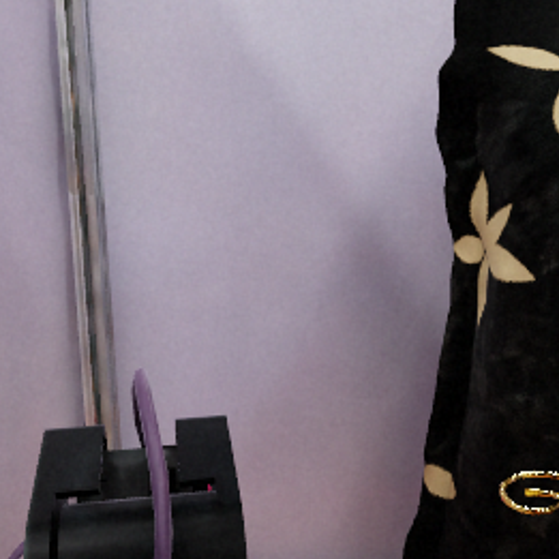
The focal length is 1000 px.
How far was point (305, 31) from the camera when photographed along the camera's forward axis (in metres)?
1.034

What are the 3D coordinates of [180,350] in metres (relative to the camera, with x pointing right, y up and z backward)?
(-0.110, -0.079, -1.133)

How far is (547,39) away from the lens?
0.831 m

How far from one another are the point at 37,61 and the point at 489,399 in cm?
56.2

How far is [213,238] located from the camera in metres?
1.099

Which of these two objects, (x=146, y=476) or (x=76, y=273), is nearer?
(x=146, y=476)

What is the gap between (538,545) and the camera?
816 millimetres

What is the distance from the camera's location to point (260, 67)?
105.0 cm

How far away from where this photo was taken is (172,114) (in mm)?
1077

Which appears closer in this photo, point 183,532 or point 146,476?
point 183,532

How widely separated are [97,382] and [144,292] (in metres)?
0.112

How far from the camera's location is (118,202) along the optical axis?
3.635 ft

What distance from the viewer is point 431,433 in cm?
94.8

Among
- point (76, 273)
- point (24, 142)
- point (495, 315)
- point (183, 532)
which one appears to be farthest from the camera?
point (76, 273)

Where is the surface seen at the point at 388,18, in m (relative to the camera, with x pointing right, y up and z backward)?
(0.112, 0.269, -1.017)

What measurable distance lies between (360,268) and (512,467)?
319 mm

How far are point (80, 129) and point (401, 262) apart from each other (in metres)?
0.369

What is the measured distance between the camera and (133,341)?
1.140 metres

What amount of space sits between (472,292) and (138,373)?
51.3cm

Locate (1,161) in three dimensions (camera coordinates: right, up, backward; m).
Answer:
(-0.259, 0.110, -0.948)

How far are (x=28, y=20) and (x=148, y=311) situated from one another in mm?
336

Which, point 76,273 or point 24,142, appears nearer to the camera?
point 24,142

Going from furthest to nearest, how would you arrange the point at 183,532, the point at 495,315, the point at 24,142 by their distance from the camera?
the point at 24,142, the point at 495,315, the point at 183,532
